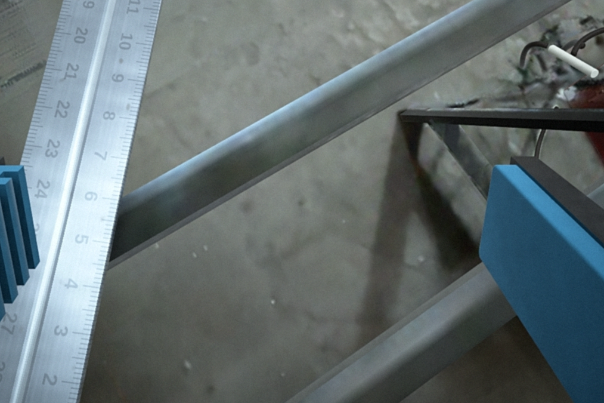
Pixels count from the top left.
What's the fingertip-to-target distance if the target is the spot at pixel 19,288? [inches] 2.8 in
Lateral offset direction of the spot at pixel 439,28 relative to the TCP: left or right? right
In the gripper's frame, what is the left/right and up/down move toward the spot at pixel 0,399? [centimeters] 5.5 cm to the left, then 5.4 cm down
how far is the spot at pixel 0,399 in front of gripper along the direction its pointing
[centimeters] 1.6 cm
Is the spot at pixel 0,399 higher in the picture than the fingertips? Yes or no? no
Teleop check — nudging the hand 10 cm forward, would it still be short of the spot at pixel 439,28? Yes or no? no
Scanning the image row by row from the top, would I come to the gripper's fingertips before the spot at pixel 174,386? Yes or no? yes
